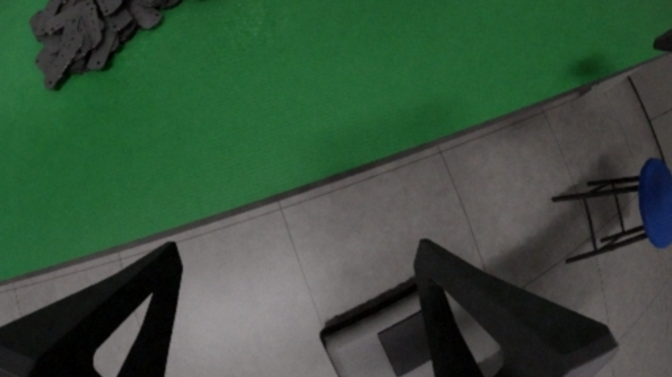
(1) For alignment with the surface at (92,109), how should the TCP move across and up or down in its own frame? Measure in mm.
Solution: In gripper coordinates, pointing the fingers straight at the surface at (92,109) calls for a shift of 246 mm left and 16 mm down.
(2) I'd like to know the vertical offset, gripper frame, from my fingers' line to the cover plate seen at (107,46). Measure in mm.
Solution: 53 mm up in the wrist view.
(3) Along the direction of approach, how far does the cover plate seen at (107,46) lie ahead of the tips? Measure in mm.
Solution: 293 mm forward.
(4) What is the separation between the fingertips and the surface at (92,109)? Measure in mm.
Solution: The surface at (92,109) is 349 mm away.
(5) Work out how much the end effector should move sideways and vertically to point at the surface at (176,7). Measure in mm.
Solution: 157 mm left and 91 mm up, then it's aligned.
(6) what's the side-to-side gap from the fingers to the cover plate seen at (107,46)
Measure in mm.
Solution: Around 239 mm left.
